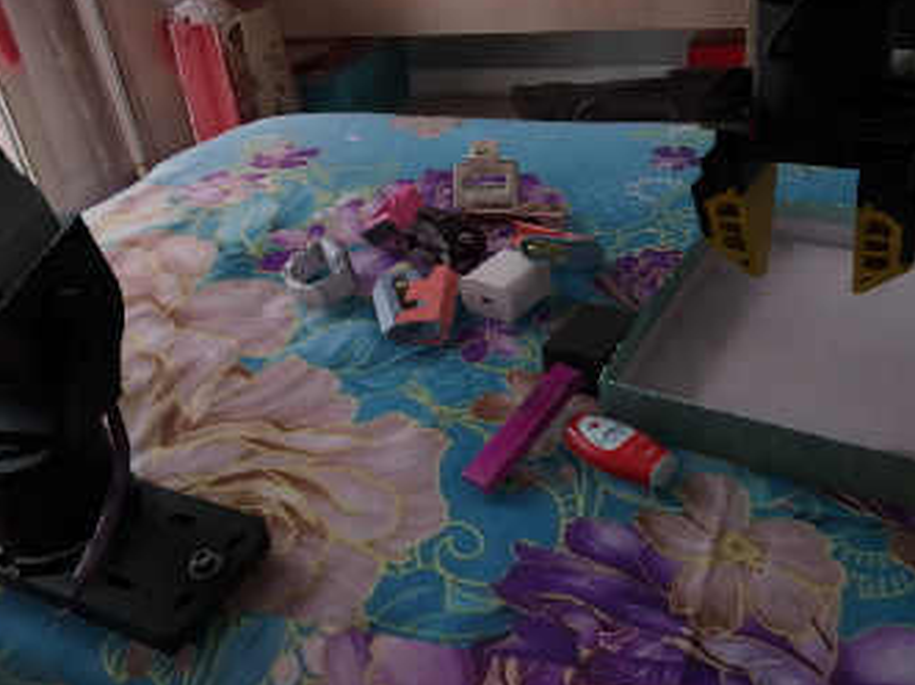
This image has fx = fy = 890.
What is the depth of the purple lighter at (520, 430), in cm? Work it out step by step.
True span ~ 8.1 cm
Edge pixels: (473, 488), (572, 369)
Span in the image = sqrt((572 - 473)**2 + (488 - 369)**2) = 155 px
Depth = focal length * true span / span in the image = 890 * 8.1 / 155 = 46.5 cm
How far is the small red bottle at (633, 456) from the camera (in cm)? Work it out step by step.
True span ~ 5.8 cm
Edge pixels: (564, 428), (673, 472)
Span in the image = sqrt((673 - 564)**2 + (472 - 428)**2) = 118 px
Depth = focal length * true span / span in the image = 890 * 5.8 / 118 = 43.7 cm
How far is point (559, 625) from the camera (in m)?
0.37
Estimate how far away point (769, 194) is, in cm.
45.2
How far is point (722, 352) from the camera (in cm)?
51.2
